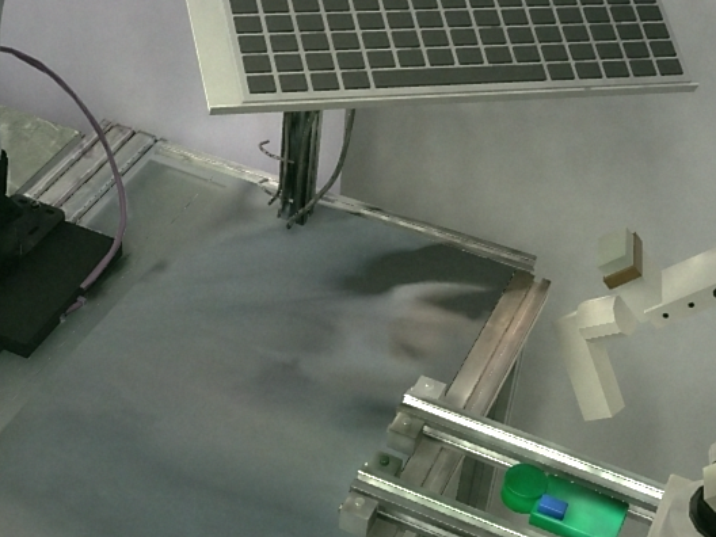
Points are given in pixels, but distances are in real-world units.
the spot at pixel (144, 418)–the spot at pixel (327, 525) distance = 0.21 meters.
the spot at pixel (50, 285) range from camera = 1.46 meters.
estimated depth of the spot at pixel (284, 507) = 1.30 meters.
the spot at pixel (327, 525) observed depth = 1.29 meters.
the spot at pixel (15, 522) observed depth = 1.26 meters.
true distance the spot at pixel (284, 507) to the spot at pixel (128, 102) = 0.62 meters.
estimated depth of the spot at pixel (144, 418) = 1.36 meters.
